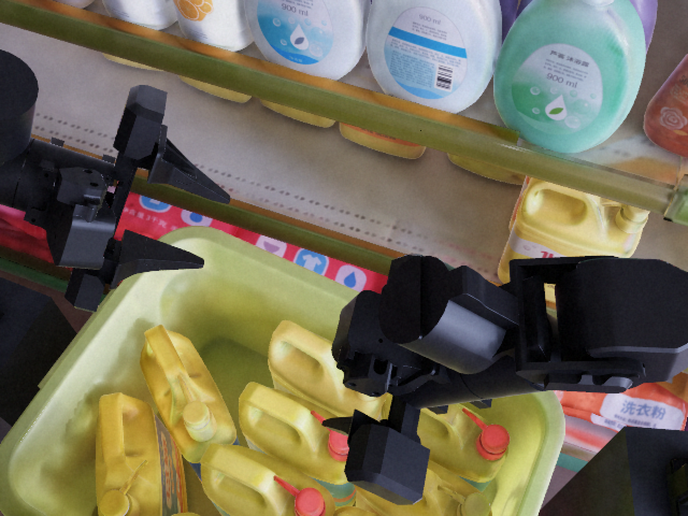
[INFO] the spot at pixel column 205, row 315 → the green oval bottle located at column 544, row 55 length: 0.56 m
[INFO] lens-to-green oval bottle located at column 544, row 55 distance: 0.71 m
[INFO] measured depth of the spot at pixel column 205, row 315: 1.03 m
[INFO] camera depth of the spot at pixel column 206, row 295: 0.98 m
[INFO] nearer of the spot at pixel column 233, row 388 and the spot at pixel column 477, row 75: The spot at pixel column 477, row 75
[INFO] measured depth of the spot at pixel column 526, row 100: 0.76 m
